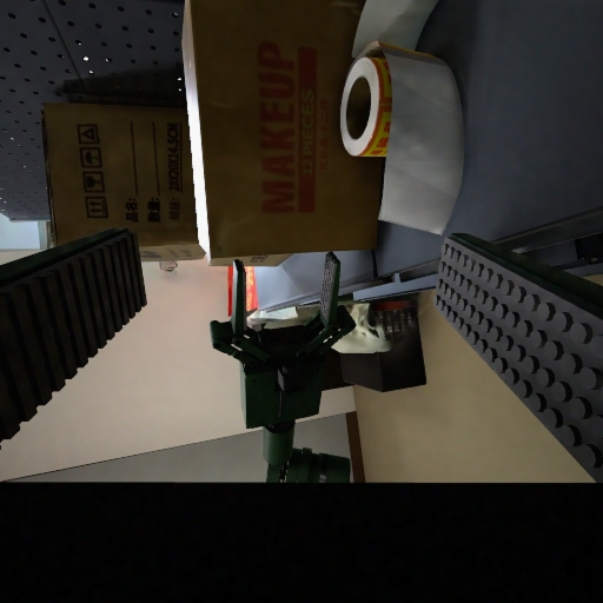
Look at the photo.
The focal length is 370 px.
<question>Depth of pixel x=317, y=38 from the viewer in centimetres? Digits only.</question>
<answer>30.1</answer>
<question>pixel x=491, y=469 vs pixel x=131, y=239, which is further away</question>
<answer>pixel x=491, y=469</answer>
<question>what is distance between pixel x=320, y=280 and pixel x=310, y=275
Answer in centimetres. Digits only.</question>
<answer>4.7</answer>
